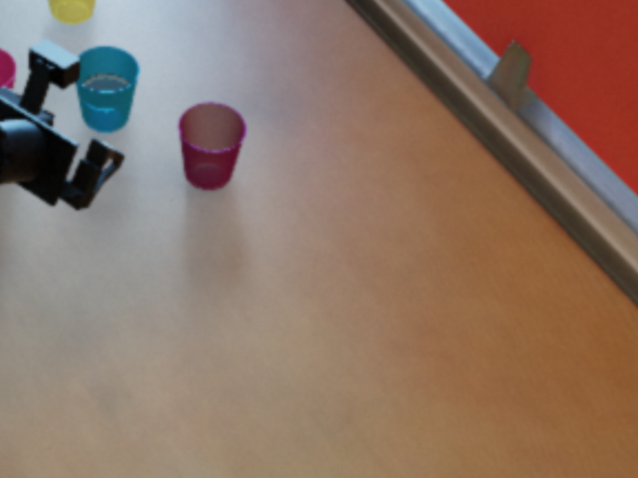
[request] Measure the purple plastic cup at x=209, y=140 to point x=455, y=346, straight line.
[reply] 38 centimetres
[request] Please estimate how far the blue plastic cup at x=111, y=65 lies from point x=27, y=156.
[reply] 39 centimetres
[request] How much is the distance from point x=371, y=379 to point x=218, y=432?
[reply] 18 centimetres
[request] Distance, point x=131, y=147 to point x=554, y=377?
[reply] 56 centimetres
[request] Report the depth value at the blue plastic cup at x=111, y=65.
[reply] 154 centimetres
